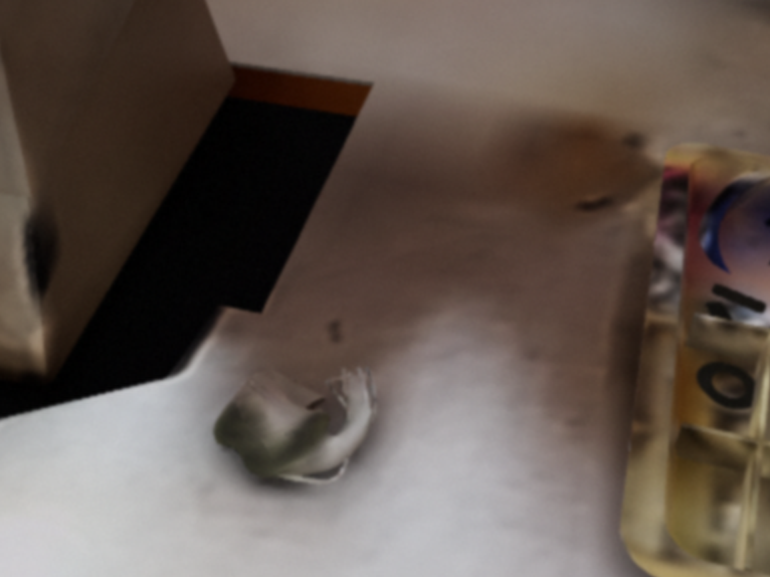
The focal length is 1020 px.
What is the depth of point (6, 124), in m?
0.208
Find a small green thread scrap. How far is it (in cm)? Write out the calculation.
Position in the image: (263, 442)
Endpoints: (213, 430), (369, 424)
Span in the image = √((369 - 213)² + (430 - 424)²) = 156 px
Real span ≈ 3.5 cm
Depth = focal length × real span / span in the image = 1020 × 3.5 / 156 = 22.9 cm
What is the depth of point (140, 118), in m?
0.276
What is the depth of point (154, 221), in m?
0.304
